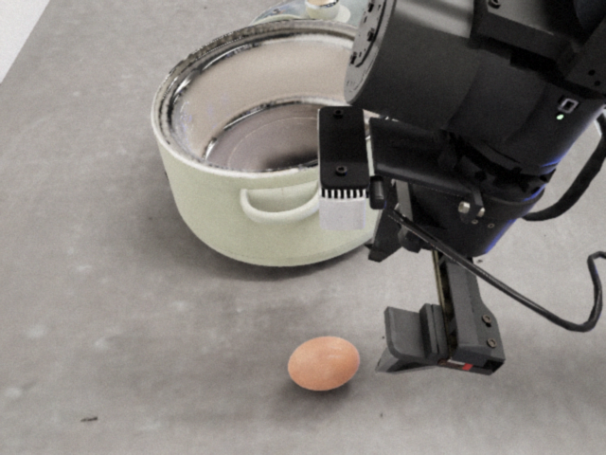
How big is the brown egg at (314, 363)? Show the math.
Real size ≈ 5.6 cm
Edge pixels: (289, 363), (359, 363)
Apparent size = 359 − 289 = 70 px
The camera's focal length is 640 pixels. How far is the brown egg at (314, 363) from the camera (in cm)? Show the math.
Depth = focal length × real size ÷ apparent size = 640 × 5.6 ÷ 70 = 51.2 cm
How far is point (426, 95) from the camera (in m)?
0.264
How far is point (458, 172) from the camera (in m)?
0.307
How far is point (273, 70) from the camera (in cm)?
69.6
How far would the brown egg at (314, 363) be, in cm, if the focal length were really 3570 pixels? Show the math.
Depth = focal length × real size ÷ apparent size = 3570 × 5.6 ÷ 70 = 285.6 cm
